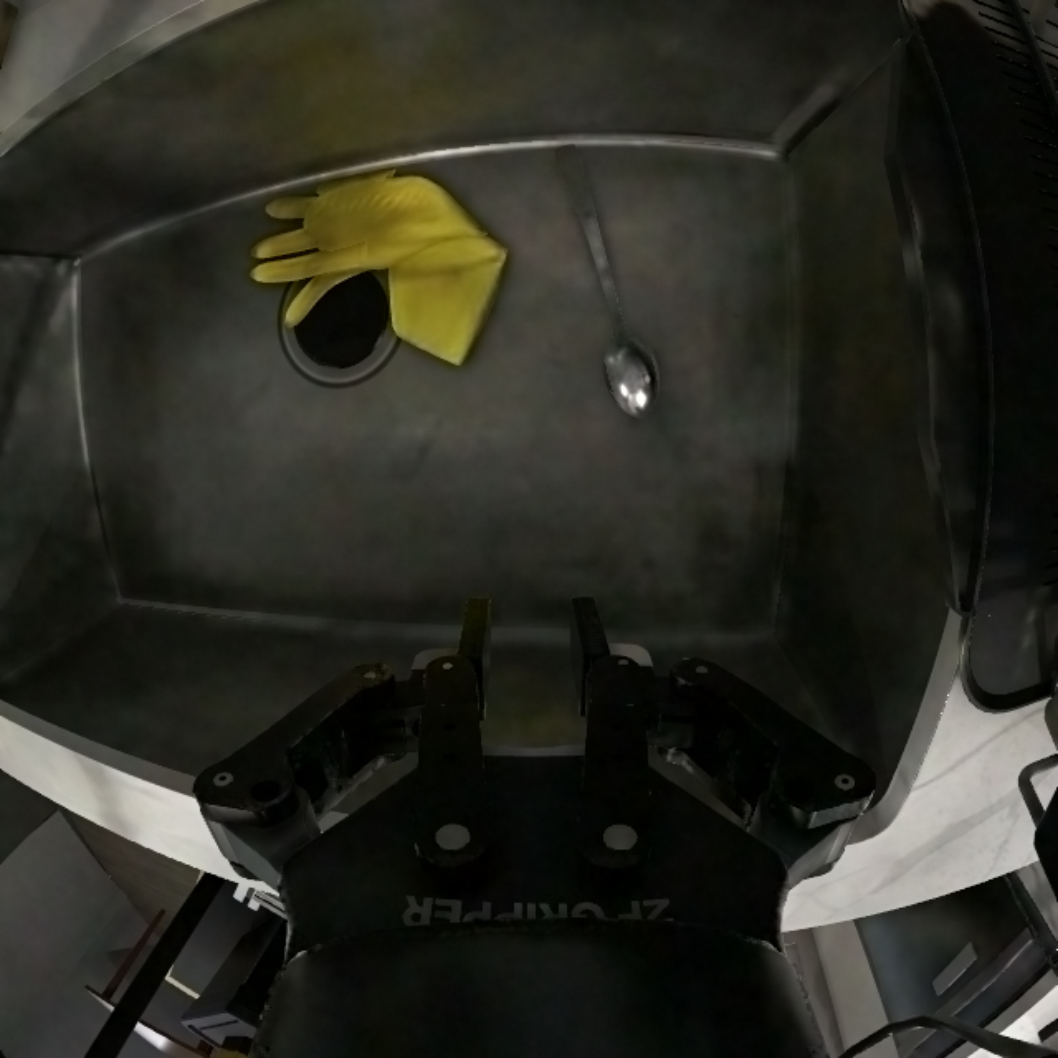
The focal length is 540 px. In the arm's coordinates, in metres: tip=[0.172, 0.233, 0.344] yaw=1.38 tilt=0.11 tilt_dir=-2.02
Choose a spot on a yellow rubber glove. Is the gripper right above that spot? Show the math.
Yellow rubber glove: at (428, 223)
Spot straight below the gripper: (563, 475)
Error right in the picture ≈ -0.098 m
Error up in the picture ≈ 0.194 m
Picture right, in the arm's axes = (cos(yaw), sin(yaw)) = (cos(1.38), sin(1.38)) = (0.190, 0.982)
Picture up, in the arm's axes = (-sin(yaw), cos(yaw)) = (-0.982, 0.190)
Move = error right · picture right + error up · picture up = -0.098 · (0.190, 0.982) + 0.194 · (-0.982, 0.190) = (-0.209, -0.059) m
New position = tip + move = (0.172, 0.233) + (-0.209, -0.059) = (-0.037, 0.174) m
Length of the move = √((-0.209)² + (-0.059)²) = 0.217 m
Lined up (within 0.02 m)? 0.217 ≥ 0.02, so no
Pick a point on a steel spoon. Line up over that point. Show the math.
Steel spoon: at (625, 357)
Spot straight below the gripper: (563, 475)
Error right in the picture ≈ 0.045 m
Error up in the picture ≈ 0.090 m
Picture right, in the arm's axes = (cos(yaw), sin(yaw)) = (cos(1.38), sin(1.38)) = (0.190, 0.982)
Picture up, in the arm's axes = (-sin(yaw), cos(yaw)) = (-0.982, 0.190)
Move = error right · picture right + error up · picture up = 0.045 · (0.190, 0.982) + 0.090 · (-0.982, 0.190) = (-0.080, 0.061) m
New position = tip + move = (0.172, 0.233) + (-0.080, 0.061) = (0.092, 0.294) m
Length of the move = √((-0.080)² + 0.061²) = 0.101 m
Already lined up (within 0.02 m)? 0.101 ≥ 0.02, so no
